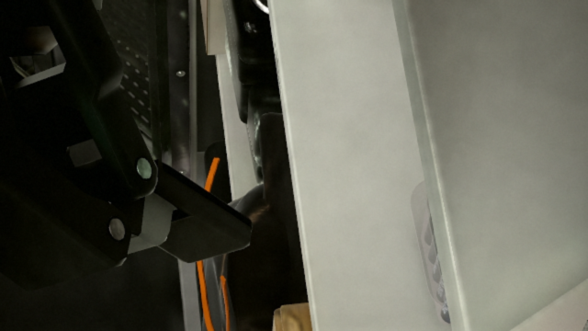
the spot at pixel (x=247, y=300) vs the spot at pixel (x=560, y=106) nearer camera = The spot at pixel (x=560, y=106).
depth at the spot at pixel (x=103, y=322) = 1907 mm.
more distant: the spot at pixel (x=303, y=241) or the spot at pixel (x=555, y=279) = The spot at pixel (x=303, y=241).
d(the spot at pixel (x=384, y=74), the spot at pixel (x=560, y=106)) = 390 mm.
